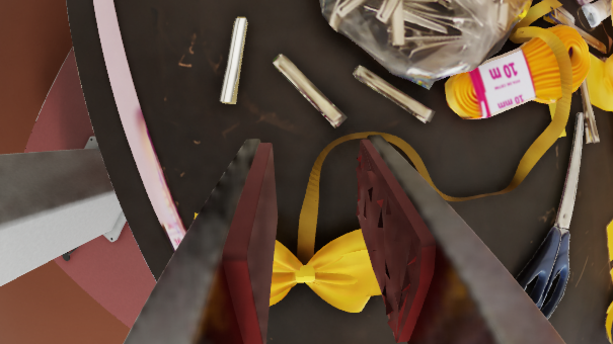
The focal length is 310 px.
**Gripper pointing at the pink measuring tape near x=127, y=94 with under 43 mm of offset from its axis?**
no

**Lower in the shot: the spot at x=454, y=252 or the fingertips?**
the spot at x=454, y=252

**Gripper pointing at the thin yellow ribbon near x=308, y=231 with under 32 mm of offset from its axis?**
no

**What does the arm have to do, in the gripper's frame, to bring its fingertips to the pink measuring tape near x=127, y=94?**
98 mm left; 13 mm up; 82 mm forward

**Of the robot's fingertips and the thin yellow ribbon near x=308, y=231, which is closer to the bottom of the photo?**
the thin yellow ribbon near x=308, y=231

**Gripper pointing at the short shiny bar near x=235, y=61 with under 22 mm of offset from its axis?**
no

